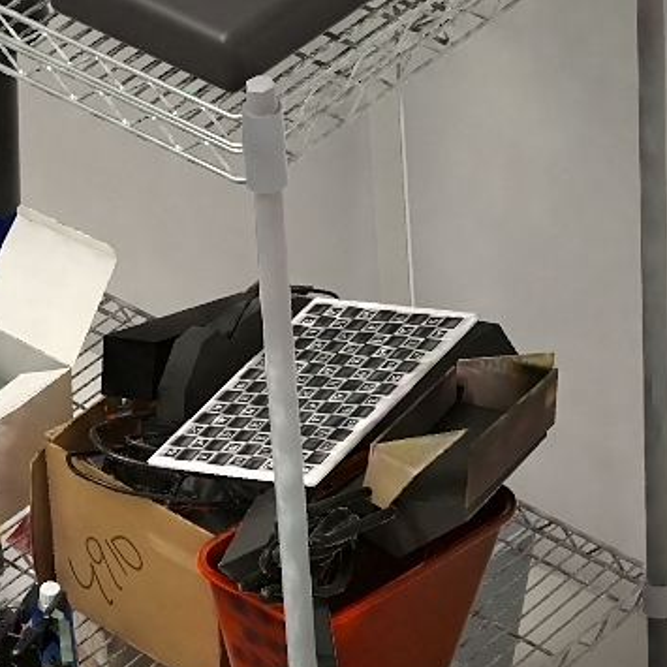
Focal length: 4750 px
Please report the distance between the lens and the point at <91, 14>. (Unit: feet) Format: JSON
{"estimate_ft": 13.2}

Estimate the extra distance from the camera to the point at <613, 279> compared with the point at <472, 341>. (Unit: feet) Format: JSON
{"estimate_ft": 2.8}

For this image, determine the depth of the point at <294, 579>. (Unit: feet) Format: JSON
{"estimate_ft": 13.8}

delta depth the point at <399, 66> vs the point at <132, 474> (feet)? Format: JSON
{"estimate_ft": 3.0}

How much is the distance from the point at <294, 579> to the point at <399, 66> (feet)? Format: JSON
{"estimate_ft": 4.7}

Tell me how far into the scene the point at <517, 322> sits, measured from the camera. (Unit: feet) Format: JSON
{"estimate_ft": 18.5}

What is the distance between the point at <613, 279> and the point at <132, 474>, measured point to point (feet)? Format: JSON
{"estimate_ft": 3.4}

